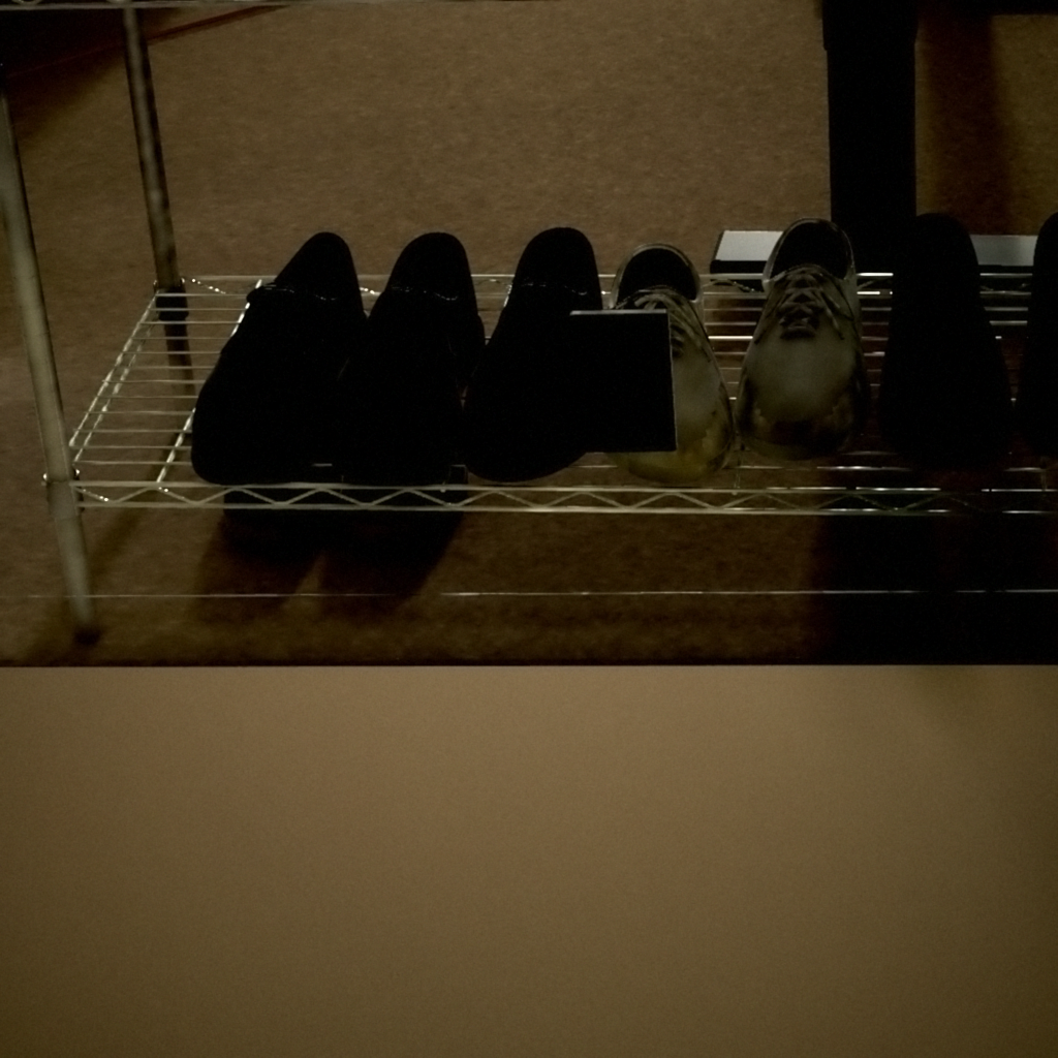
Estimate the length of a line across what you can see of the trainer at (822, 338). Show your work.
True span ≈ 9.1 cm
Opposite edges: (752, 338), (861, 338)
Span in the image = 861 - 752 = 109 px
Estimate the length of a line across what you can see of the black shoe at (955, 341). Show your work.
True span ≈ 8.8 cm
Opposite edges: (887, 341), (997, 341)
Span in the image = 997 - 887 = 110 px
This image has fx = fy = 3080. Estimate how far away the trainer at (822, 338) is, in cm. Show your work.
Distance = focal length × true span / span in the image = 3080 × 9.1 / 109 = 257.1 cm
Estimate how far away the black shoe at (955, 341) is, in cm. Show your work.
Distance = focal length × true span / span in the image = 3080 × 8.8 / 110 = 246.4 cm
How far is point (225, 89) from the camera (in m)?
3.737
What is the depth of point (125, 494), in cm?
284.4
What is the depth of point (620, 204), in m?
3.338
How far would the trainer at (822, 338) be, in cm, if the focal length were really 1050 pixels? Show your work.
Distance = focal length × true span / span in the image = 1050 × 9.1 / 109 = 87.7 cm
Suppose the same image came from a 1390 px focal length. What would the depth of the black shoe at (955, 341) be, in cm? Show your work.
Distance = focal length × true span / span in the image = 1390 × 8.8 / 110 = 111.2 cm
